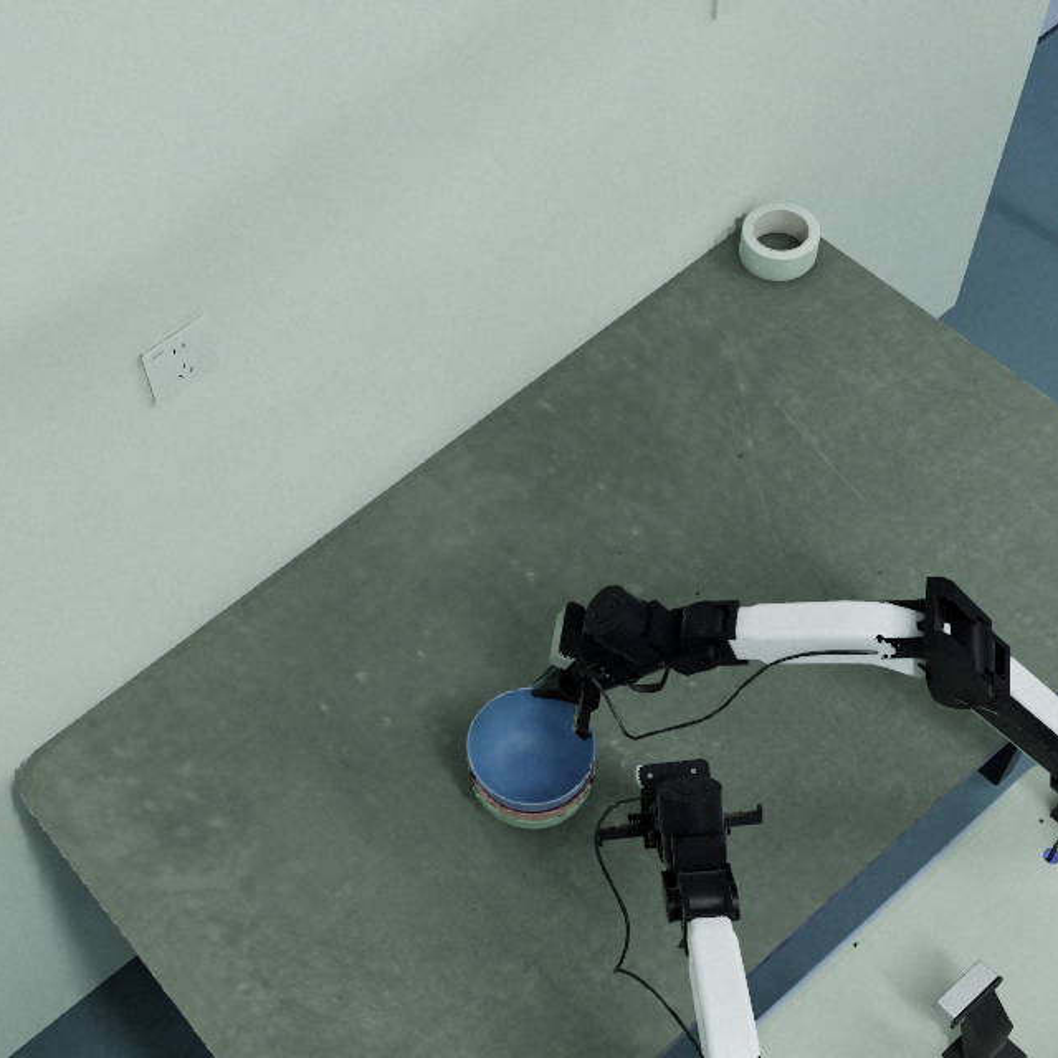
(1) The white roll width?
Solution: 0.11 meters.
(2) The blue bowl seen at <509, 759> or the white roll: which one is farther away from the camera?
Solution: The white roll.
